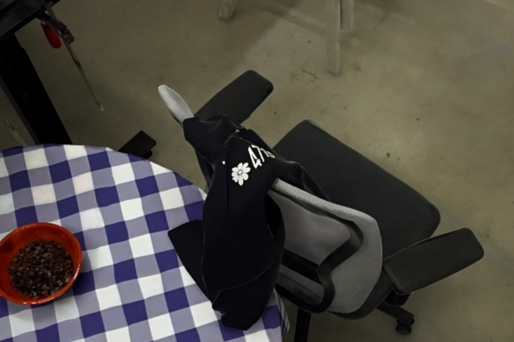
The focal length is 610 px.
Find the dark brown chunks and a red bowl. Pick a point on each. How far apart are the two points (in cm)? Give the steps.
Dark brown chunks: pixel (56, 275), depth ≈ 116.0 cm
Red bowl: pixel (20, 237), depth ≈ 116.4 cm
Offset across the image ≈ 9.9 cm
Depth offset = 116.4 − 116.0 = 0.4 cm
Distance = √(offset across the image² + depth offset²) = √(9.9² + 0.4²) = 9.9 cm
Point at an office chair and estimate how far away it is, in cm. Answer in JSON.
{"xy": [364, 248], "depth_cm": 109.6}
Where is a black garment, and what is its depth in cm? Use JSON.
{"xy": [239, 272], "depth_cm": 102.8}
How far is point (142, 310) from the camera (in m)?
1.169
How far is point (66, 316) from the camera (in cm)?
115.1
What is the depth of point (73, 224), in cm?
122.6
